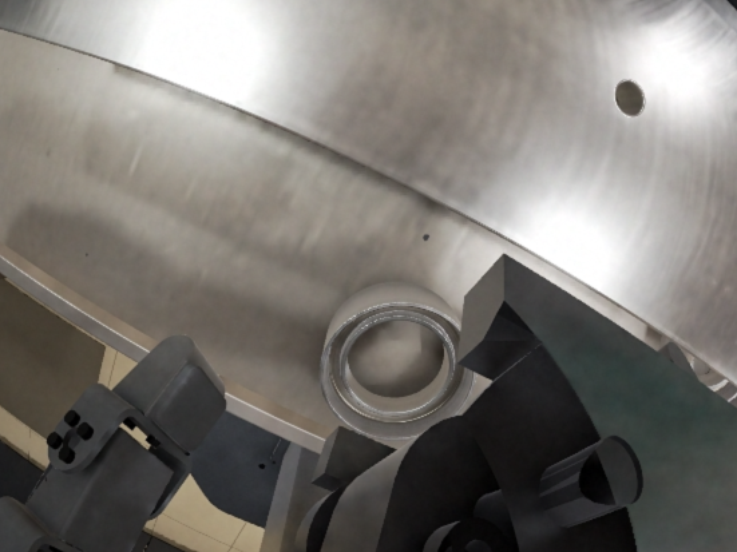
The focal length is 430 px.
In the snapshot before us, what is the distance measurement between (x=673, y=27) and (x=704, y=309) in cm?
9.7

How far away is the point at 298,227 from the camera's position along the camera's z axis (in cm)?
20.1

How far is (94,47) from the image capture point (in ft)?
0.328

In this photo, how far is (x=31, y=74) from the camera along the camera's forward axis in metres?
0.175

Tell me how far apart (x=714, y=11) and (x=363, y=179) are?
165mm

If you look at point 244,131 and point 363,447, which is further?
point 244,131

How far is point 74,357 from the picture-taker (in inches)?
42.47

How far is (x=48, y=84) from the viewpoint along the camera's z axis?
17.7 cm

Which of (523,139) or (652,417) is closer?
(652,417)

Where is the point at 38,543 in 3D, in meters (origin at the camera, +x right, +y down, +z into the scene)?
(-0.066, 0.053, 0.057)

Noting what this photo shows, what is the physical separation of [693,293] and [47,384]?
1.561 m

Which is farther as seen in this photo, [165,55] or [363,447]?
[165,55]

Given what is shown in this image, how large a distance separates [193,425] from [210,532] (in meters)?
1.543

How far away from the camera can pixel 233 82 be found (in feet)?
0.344

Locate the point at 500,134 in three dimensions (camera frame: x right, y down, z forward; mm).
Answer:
(36, -38, 109)

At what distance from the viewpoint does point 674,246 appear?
11.7 cm

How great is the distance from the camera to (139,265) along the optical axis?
0.672ft
